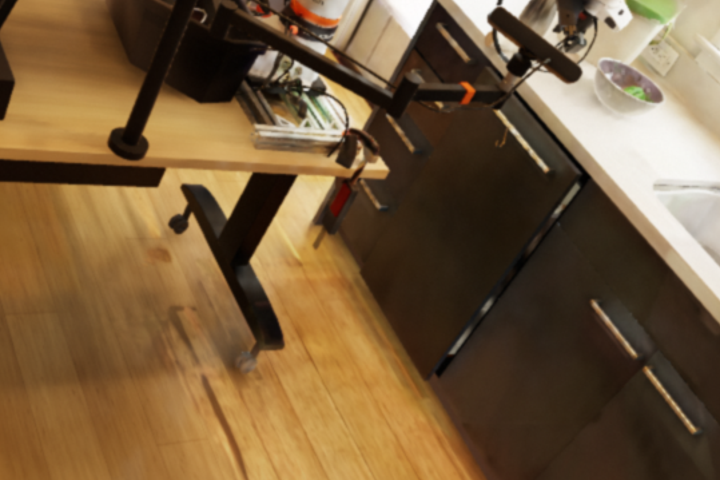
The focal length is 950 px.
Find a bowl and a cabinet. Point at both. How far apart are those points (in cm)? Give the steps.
Bowl: pixel (615, 71), depth ~ 252.3 cm
Cabinet: pixel (510, 361), depth ~ 244.1 cm
Difference across the image ~ 81.1 cm
Depth difference = 252.3 - 244.1 = 8.2 cm
Distance = sqrt(difference across the image**2 + depth difference**2) = sqrt(81.1**2 + 8.2**2) = 81.5 cm
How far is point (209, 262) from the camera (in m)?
2.830
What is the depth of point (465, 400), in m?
2.581
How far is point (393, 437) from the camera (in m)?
2.598
